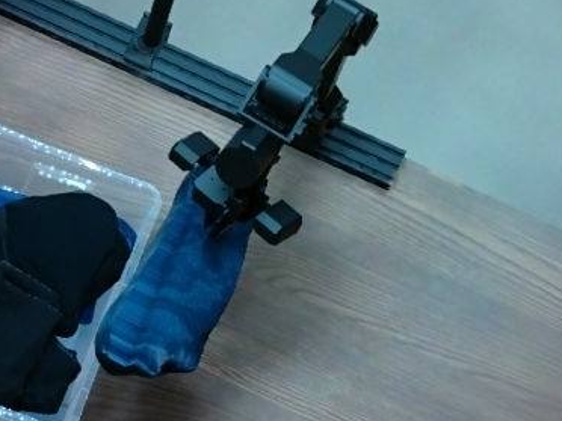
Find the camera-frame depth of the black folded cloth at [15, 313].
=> Roughly 4.65 m.
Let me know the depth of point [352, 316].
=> Roughly 4.87 m from the viewpoint.
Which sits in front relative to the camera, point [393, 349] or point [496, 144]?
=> Closer: point [393, 349]
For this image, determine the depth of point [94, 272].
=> Roughly 4.71 m from the viewpoint.
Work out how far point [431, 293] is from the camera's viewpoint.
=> Estimated at 4.90 m.
